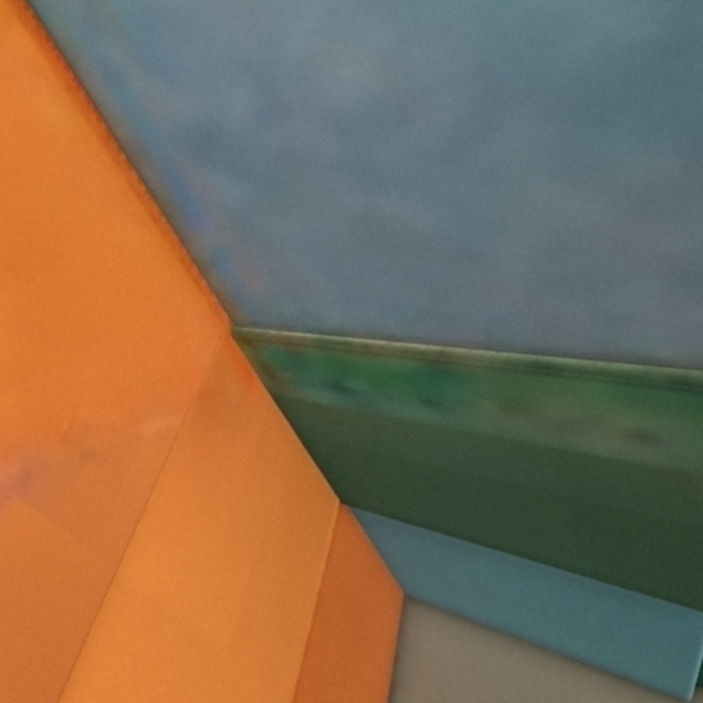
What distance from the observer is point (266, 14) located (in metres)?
0.088

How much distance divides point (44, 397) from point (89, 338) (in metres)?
0.019

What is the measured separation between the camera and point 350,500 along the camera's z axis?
309mm

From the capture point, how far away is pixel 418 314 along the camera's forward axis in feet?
0.535

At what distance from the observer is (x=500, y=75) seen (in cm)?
9.4

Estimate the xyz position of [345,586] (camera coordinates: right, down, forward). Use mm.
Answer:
(-16, 112, 334)

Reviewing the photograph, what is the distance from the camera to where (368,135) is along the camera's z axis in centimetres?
11.0

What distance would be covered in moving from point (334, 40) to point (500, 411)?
5.10 inches

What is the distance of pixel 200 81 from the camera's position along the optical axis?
104 mm

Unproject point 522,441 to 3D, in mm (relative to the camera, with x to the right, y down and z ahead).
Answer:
(47, 20, 202)

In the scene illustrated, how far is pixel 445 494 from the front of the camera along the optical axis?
260 millimetres

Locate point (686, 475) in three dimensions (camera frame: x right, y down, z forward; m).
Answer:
(0.084, 0.024, 0.191)

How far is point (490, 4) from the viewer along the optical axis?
83 millimetres

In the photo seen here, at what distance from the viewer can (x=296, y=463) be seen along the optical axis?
0.262 metres
